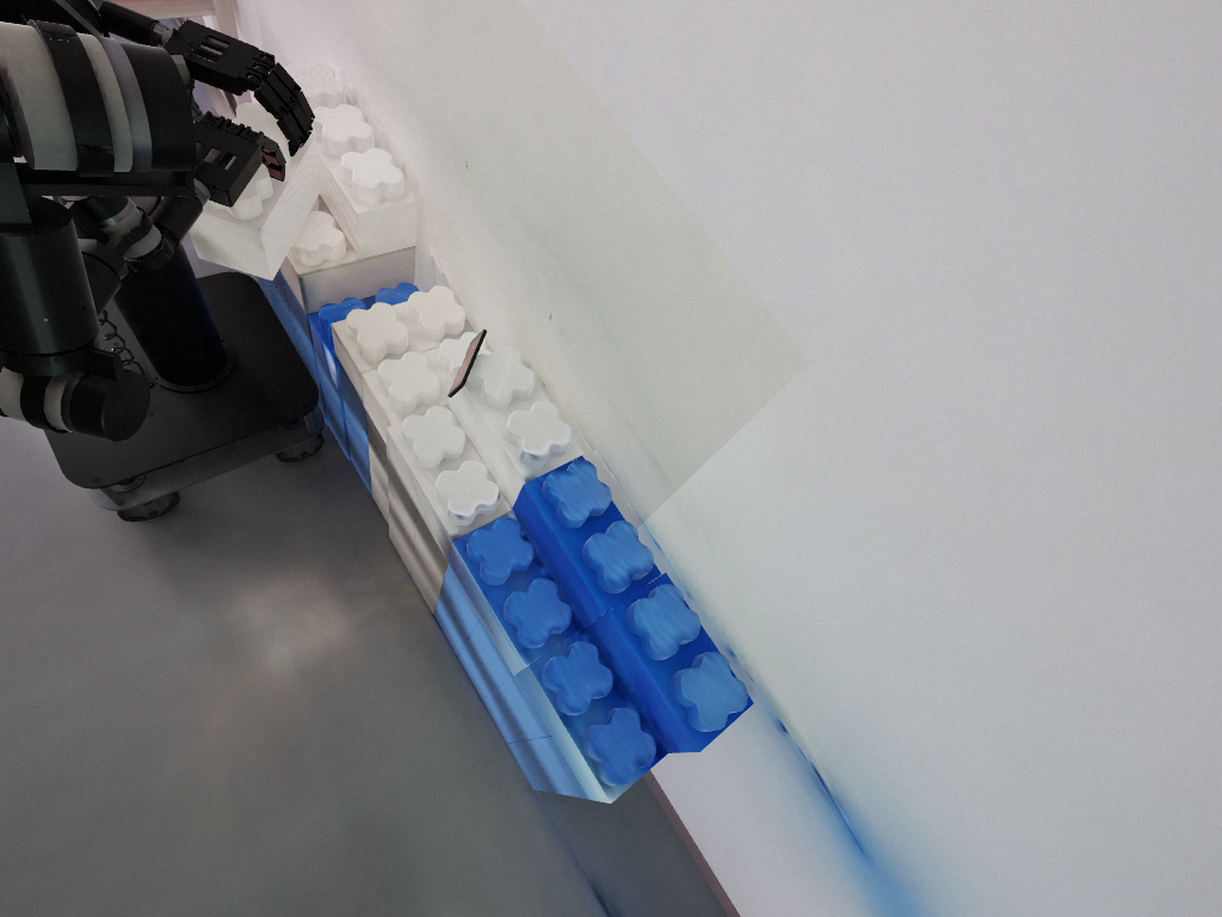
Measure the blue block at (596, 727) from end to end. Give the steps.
Real size ≈ 29.3 cm
Edges: (549, 652), (632, 784)
Size in the image = √((632 − 549)² + (784 − 652)²) = 156 px
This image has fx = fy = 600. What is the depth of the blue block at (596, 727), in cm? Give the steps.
Distance = focal length × real size / size in the image = 600 × 29.3 / 156 = 112.7 cm
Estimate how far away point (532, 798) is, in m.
1.79
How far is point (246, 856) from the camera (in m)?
1.53
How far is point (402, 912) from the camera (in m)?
1.58
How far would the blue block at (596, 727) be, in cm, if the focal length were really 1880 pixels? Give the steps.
Distance = focal length × real size / size in the image = 1880 × 29.3 / 156 = 353.1 cm
